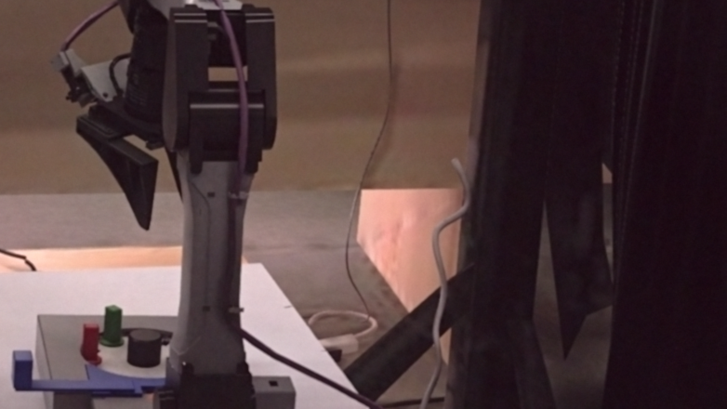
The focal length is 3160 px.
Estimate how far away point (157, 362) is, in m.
3.11
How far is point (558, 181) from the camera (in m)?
4.50
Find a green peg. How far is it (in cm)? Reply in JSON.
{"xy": [112, 341], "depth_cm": 315.1}
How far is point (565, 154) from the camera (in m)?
4.49
